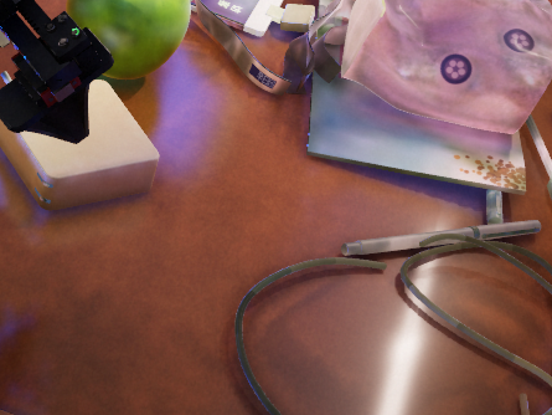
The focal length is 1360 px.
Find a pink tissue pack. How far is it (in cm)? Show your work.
Pixel: (392, 36)
Edges: (351, 13), (550, 80)
Span in pixels = sqrt((550 - 351)^2 + (80 - 13)^2) = 210 px
Actual span ≈ 14.6 cm
Depth = focal length * actual span / span in pixels = 1360 * 14.6 / 210 = 94.6 cm
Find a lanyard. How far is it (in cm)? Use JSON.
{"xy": [295, 73], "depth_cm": 95.5}
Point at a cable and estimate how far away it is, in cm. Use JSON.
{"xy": [259, 392], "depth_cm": 71.0}
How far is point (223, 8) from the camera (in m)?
0.992
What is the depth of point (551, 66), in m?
0.889
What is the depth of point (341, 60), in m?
0.969
